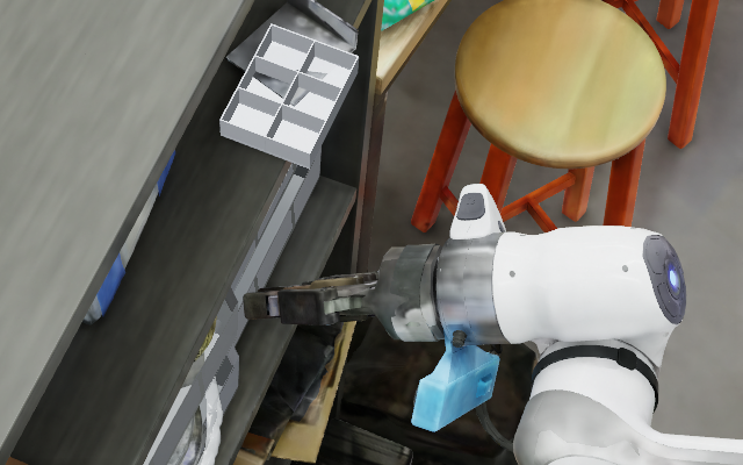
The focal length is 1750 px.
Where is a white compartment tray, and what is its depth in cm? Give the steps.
Position in the image: (271, 130)
Edge pixels: (244, 73), (334, 118)
Span in pixels = √((334 - 244)² + (118 - 73)²) = 101 px
Physical span ≈ 9.4 cm
Depth = focal length · physical span / span in pixels = 1750 · 9.4 / 101 = 162.9 cm
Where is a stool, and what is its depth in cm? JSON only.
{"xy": [610, 99], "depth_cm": 270.9}
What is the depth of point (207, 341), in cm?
166.4
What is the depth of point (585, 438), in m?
1.300
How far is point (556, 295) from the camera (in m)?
1.317
